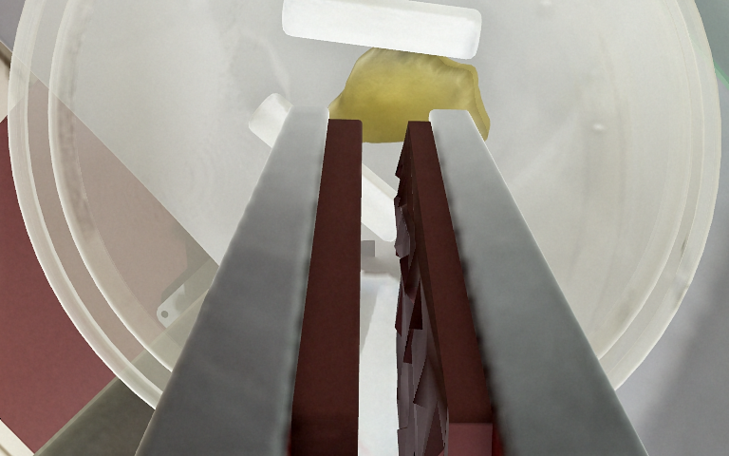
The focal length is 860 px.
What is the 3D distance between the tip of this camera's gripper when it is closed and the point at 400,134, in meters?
0.096

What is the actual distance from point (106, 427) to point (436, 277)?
331 mm

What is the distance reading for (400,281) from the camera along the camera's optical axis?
75mm

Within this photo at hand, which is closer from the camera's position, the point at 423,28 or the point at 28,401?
the point at 423,28

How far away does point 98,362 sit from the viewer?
758 millimetres

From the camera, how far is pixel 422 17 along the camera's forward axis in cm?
16.6

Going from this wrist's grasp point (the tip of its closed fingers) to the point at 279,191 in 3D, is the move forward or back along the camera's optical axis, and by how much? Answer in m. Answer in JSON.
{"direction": "back", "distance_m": 0.022}

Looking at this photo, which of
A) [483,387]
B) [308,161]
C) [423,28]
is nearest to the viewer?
[483,387]

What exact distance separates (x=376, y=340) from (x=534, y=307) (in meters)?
0.033

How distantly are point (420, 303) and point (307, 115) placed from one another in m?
0.028

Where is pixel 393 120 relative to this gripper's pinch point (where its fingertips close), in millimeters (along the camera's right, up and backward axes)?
(5, 21, -93)

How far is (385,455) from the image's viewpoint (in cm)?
8.3

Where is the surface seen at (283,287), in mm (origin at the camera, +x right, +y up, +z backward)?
(-4, -3, -47)

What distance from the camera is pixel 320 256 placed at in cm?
5.2

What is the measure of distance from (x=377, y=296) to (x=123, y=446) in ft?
0.999

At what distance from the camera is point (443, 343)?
1.71 inches

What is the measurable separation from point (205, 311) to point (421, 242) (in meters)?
0.016

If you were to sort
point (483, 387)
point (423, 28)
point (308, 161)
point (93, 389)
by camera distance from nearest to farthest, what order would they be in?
point (483, 387), point (308, 161), point (423, 28), point (93, 389)

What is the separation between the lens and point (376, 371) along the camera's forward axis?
0.078m

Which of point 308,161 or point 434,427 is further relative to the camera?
point 308,161

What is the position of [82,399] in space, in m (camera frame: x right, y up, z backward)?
(-0.253, -0.154, -0.771)

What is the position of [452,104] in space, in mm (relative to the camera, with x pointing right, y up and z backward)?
(18, 25, -172)

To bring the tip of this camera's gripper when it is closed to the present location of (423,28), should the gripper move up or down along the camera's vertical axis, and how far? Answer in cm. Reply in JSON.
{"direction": "up", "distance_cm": 3.8}

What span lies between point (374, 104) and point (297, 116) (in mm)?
99

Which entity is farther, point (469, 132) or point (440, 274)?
point (469, 132)

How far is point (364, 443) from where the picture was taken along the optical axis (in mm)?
82

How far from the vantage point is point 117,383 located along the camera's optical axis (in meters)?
0.390
